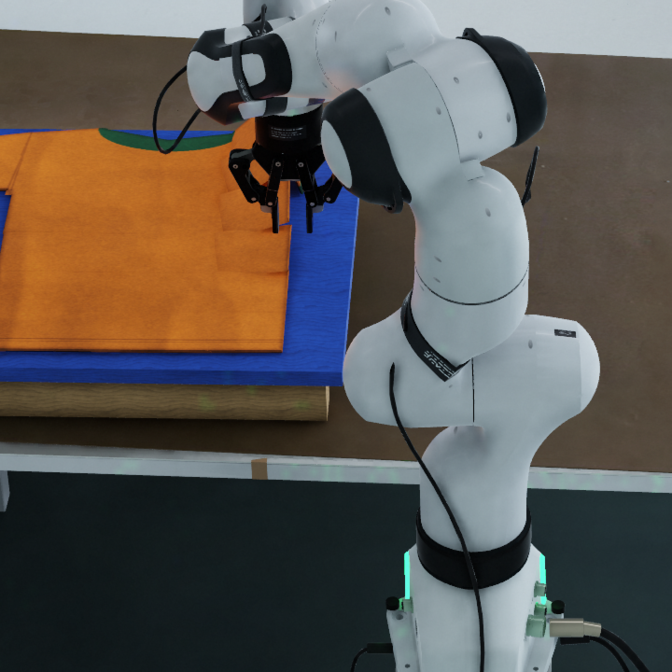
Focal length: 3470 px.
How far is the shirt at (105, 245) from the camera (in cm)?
392.3
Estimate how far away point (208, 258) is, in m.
3.894
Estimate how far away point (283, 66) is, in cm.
341.8
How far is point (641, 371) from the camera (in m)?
3.859
